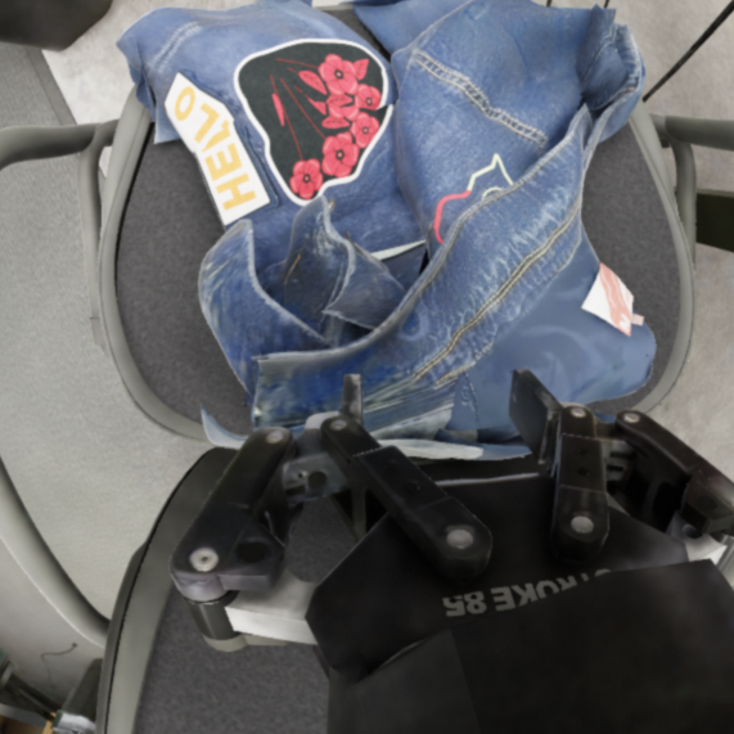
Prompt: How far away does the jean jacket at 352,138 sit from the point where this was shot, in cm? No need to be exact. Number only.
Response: 27

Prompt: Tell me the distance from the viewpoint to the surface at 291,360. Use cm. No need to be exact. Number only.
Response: 20

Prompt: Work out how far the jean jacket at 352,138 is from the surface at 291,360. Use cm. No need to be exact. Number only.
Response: 18

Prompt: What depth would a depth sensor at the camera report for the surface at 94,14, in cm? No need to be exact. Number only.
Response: 52

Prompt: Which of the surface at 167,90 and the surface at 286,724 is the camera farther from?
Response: surface at 167,90

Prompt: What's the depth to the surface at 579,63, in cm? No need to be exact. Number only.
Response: 24

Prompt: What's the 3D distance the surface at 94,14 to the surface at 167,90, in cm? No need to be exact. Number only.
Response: 69

